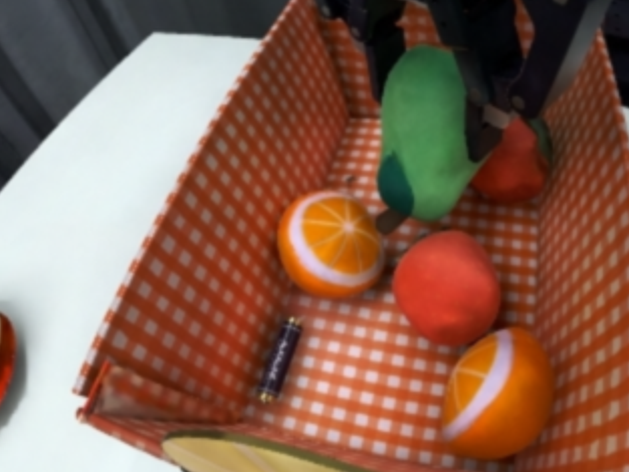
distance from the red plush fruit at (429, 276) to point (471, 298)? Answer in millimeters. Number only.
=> 20
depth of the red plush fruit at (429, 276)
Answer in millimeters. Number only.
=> 191
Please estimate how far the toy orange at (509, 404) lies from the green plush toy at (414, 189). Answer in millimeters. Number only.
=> 99
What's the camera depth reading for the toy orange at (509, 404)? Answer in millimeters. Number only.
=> 148
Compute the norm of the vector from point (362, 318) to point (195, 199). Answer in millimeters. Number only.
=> 102
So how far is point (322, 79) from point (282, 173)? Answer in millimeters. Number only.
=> 76
